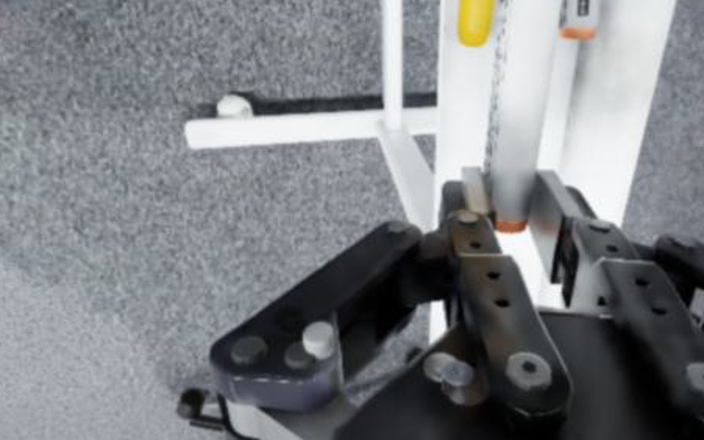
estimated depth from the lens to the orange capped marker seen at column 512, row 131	14.0 cm.
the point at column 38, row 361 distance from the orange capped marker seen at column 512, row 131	142.4 cm.
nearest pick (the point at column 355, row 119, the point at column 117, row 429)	The point at column 355, row 119.
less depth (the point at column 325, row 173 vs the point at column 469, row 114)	The point at column 469, row 114.
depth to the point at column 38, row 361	126.4 cm.
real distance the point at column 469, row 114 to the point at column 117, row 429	150.7 cm.
